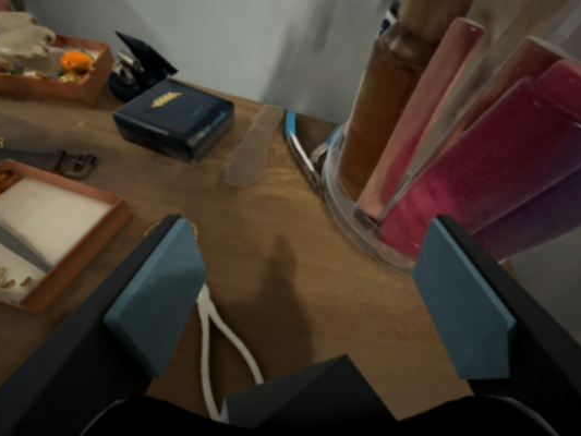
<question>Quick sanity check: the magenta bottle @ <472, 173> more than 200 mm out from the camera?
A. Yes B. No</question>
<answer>B</answer>
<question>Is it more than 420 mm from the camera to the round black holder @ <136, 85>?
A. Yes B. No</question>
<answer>B</answer>
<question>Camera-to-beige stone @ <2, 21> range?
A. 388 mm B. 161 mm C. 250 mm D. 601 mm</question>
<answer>C</answer>
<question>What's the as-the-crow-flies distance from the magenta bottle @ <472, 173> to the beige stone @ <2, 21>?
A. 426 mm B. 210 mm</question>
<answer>A</answer>
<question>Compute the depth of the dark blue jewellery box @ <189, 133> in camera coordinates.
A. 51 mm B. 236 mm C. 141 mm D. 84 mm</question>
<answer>B</answer>
